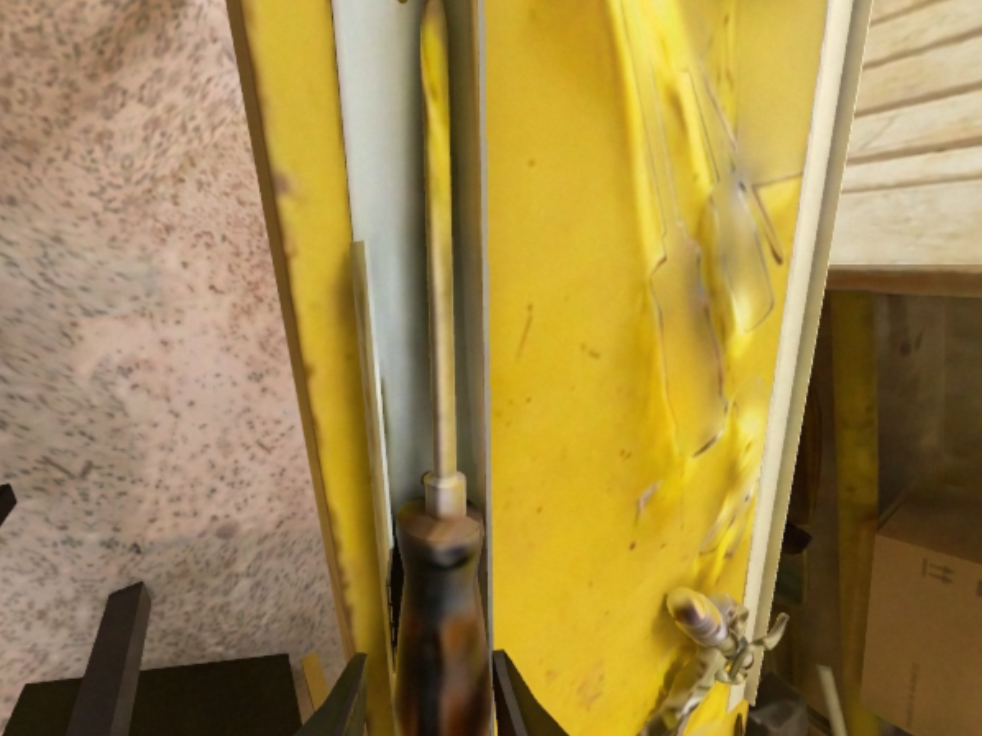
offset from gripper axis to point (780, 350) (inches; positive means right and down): [+10, -6]
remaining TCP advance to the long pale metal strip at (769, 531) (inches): 7
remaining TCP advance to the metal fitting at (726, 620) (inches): 5
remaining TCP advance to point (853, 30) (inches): 2
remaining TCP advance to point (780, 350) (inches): 4
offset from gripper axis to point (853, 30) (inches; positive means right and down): [+10, -13]
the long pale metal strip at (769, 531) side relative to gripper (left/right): right
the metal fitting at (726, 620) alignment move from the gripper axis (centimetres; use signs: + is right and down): [+20, +4]
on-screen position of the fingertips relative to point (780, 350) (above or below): below
